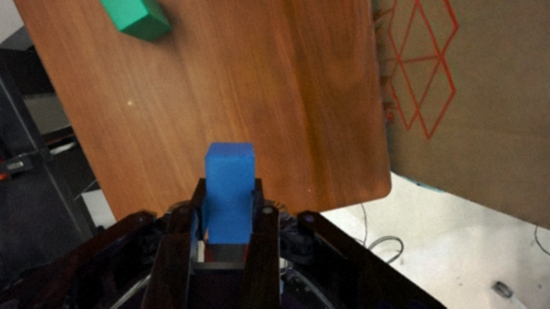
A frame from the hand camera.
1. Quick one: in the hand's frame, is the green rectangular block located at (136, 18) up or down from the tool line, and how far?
up by 0.118 meters
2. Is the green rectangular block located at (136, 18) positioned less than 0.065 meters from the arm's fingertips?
no
